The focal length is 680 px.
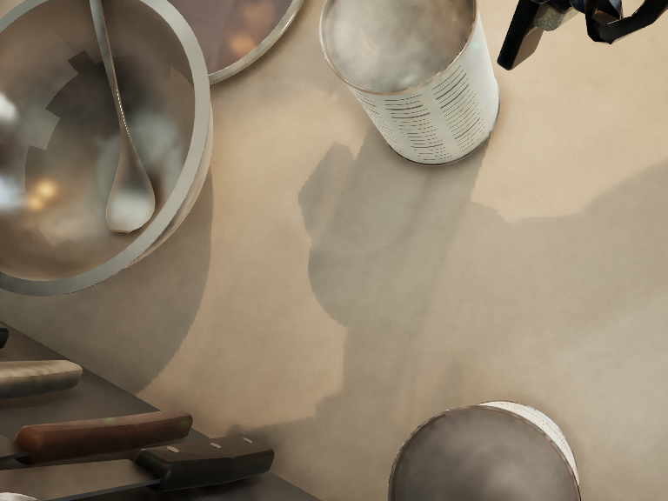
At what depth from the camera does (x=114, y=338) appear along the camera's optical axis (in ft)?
1.529

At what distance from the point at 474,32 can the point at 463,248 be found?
0.134 metres

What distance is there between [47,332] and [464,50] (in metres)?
0.350

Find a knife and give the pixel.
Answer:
(226, 451)

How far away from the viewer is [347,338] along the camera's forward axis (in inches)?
16.27

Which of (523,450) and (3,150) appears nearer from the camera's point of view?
(523,450)

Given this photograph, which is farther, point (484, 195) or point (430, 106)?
point (484, 195)

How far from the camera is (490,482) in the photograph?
0.903 feet

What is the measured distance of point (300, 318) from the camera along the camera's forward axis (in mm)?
425

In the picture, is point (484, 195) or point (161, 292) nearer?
point (484, 195)

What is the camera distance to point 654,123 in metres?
0.380

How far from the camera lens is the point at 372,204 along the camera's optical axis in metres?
0.424

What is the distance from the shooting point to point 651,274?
0.366m

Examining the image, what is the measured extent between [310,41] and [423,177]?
0.417 feet

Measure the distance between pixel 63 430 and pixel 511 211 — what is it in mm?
261

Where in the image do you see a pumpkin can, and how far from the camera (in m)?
(445, 90), 0.323 m

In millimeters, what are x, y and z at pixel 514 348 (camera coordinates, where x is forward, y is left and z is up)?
(381, -101, -55)

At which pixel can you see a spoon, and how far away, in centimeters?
[138,206], 47.0 centimeters

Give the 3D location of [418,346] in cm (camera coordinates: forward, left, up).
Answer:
(39.9, -4.9, -5.6)

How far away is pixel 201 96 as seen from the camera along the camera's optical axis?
0.387 m
